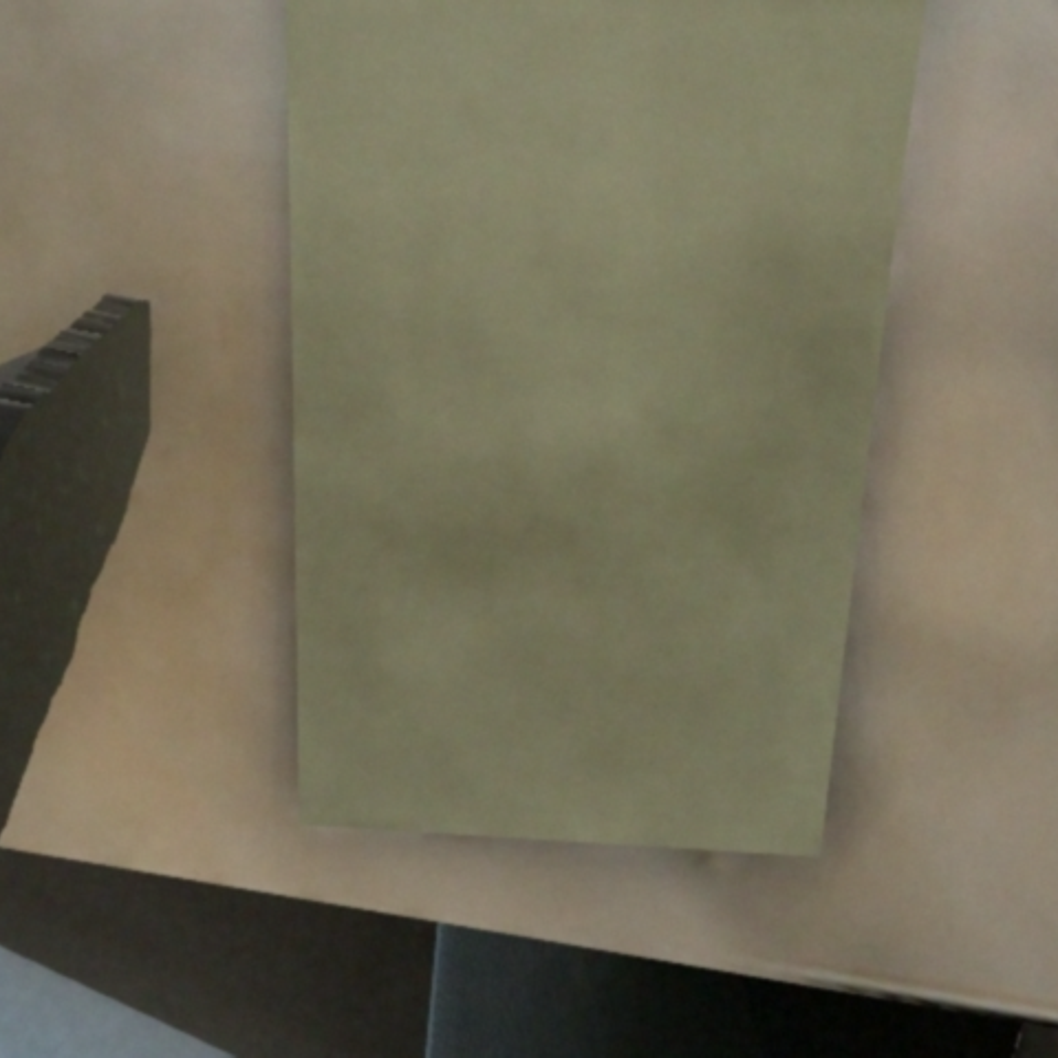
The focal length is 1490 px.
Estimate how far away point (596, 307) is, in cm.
16.1
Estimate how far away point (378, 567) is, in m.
0.172
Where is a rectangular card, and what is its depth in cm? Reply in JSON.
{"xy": [653, 620], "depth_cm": 17.3}
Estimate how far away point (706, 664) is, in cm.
17.5
